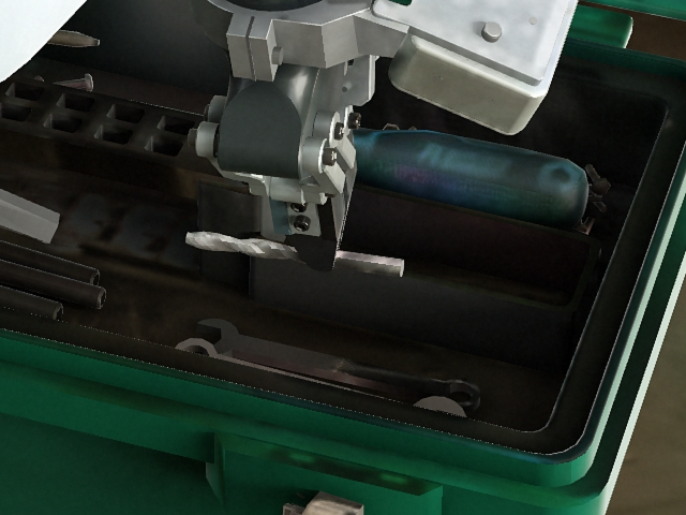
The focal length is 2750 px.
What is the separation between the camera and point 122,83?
3.598 feet

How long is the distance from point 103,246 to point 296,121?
268 mm

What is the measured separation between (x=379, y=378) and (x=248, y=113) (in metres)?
0.219

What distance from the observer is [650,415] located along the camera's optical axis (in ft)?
3.732

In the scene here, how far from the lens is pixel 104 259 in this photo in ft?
3.344

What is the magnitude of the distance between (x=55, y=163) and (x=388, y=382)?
0.481ft

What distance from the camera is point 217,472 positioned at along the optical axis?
0.918 m

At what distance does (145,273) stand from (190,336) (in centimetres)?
3.7

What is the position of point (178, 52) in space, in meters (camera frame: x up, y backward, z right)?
(0.081, -1.086, -0.065)

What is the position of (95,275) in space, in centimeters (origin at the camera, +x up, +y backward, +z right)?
(-0.6, -100.2, -9.0)

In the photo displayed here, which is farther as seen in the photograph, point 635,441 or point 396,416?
point 635,441

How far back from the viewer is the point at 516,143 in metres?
1.060

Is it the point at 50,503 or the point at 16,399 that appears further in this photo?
the point at 50,503

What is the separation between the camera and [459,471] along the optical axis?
891 millimetres

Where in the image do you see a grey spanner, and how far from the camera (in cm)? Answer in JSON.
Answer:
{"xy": [363, 374], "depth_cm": 97.1}

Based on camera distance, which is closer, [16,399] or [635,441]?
[16,399]

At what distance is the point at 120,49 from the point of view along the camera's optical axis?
1094mm

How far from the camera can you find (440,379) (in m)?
0.977
